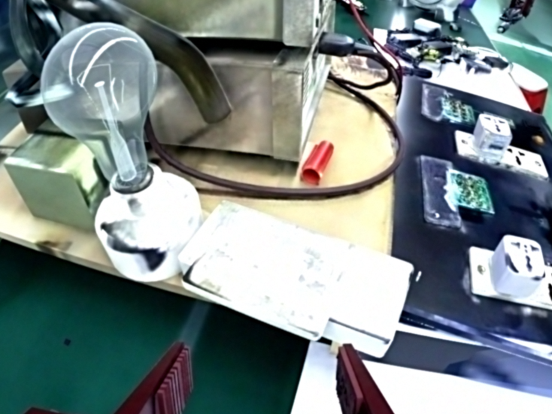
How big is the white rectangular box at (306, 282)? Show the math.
Physical span: about 15.1 cm
Opposite edges: (188, 242), (400, 315)
Span in pixels = sqrt((400 - 188)^2 + (315 - 242)^2) = 224 px
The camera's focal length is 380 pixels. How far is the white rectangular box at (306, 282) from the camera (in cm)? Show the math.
Distance = focal length * physical span / span in pixels = 380 * 15.1 / 224 = 25.6 cm
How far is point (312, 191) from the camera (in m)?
0.320
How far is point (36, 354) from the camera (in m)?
0.310
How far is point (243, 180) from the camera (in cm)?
34.4
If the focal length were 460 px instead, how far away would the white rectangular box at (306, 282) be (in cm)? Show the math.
Distance = focal length * physical span / span in pixels = 460 * 15.1 / 224 = 31.0 cm
